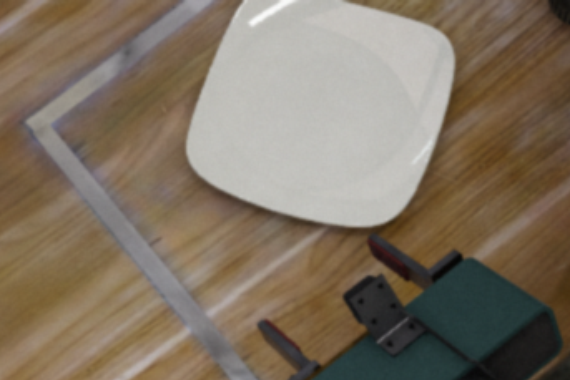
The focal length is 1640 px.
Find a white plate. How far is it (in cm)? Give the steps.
Position in the image: (324, 113)
Opposite edges: (208, 74), (435, 142)
Span in the image = sqrt((435 - 208)^2 + (142 - 74)^2) = 237 px
Real span ≈ 21.1 cm
Depth = focal length * real span / span in the image = 1640 * 21.1 / 237 = 146.0 cm
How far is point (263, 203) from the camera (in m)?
1.421
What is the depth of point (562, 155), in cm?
142.9
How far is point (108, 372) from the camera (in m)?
1.406
